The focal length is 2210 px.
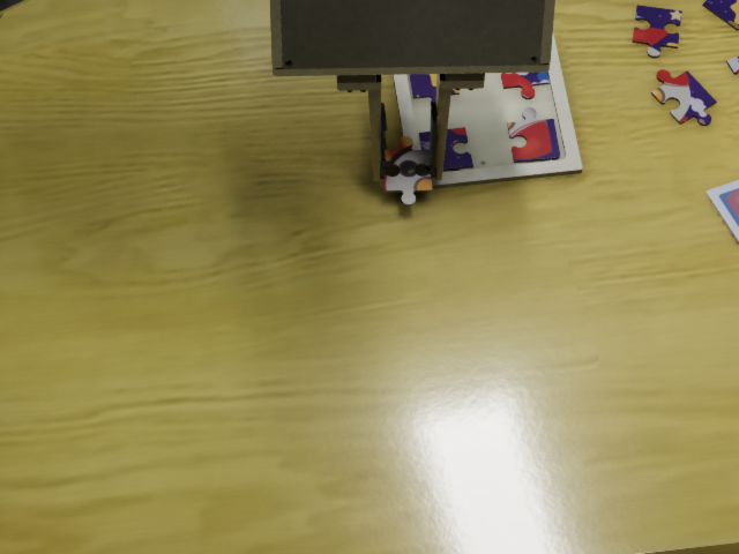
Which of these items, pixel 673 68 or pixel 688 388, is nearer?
pixel 688 388

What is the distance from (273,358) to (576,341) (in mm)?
185

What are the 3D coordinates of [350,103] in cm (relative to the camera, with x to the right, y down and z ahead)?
(-1.2, -11.3, 143.8)

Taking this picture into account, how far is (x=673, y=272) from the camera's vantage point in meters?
1.374

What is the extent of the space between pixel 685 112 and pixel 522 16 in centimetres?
19.4

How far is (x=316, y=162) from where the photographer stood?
1415mm

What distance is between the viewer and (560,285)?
1.369 meters

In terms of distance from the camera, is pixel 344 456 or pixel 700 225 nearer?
pixel 344 456

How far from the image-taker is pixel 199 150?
1.419m

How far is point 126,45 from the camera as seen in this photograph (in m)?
1.461

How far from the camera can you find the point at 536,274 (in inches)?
54.06

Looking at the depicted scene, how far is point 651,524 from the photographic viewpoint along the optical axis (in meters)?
1.287

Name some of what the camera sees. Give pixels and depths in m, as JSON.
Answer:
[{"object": "white puzzle board", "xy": [485, 124], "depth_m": 1.427}]

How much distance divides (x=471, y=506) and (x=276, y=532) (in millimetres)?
115

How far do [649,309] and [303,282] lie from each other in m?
0.214

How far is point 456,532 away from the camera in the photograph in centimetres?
128.3

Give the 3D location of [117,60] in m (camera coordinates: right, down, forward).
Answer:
(-0.166, -0.142, 1.455)
